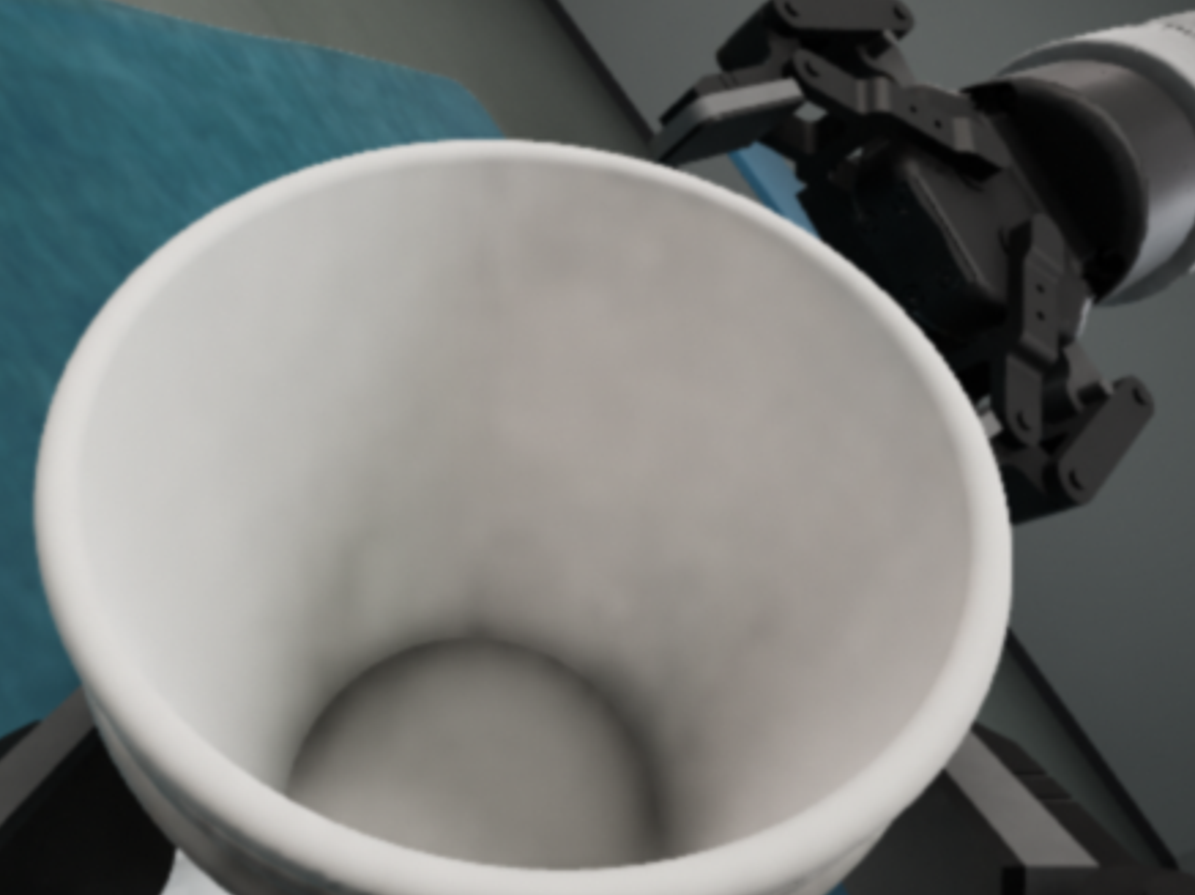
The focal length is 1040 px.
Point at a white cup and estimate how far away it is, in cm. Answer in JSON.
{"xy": [663, 600], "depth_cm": 13.4}
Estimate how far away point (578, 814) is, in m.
0.139
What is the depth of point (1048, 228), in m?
0.275
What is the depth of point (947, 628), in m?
0.074
